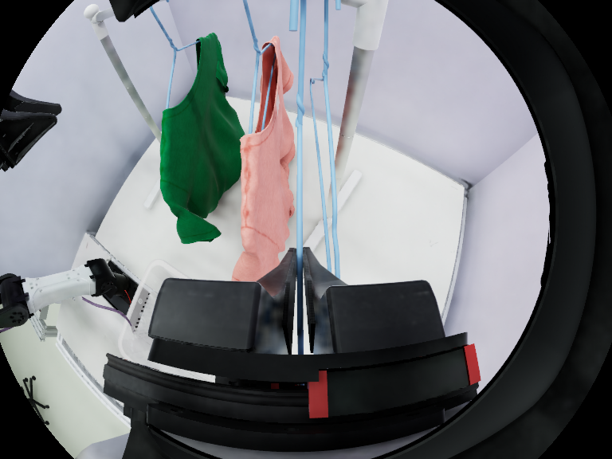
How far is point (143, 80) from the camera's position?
0.500 meters

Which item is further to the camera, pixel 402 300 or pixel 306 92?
pixel 306 92

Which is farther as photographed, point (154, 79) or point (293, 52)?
point (154, 79)

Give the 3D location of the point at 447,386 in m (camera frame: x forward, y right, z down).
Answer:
(0.026, 0.024, 0.026)

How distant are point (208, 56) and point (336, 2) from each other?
1.146 feet

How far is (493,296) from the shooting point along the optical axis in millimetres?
396

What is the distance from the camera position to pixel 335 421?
2.8cm

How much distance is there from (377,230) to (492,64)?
535 mm

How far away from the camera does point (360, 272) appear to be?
54.9 centimetres

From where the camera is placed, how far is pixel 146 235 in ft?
1.819

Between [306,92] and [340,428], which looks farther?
[306,92]

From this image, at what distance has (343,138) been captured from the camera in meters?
0.272

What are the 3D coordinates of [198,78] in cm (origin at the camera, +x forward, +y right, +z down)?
(29.5, -18.6, -26.0)

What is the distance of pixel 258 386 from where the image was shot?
0.065 metres

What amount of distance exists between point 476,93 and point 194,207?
690mm

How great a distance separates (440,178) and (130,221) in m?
1.029

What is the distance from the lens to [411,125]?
0.584m
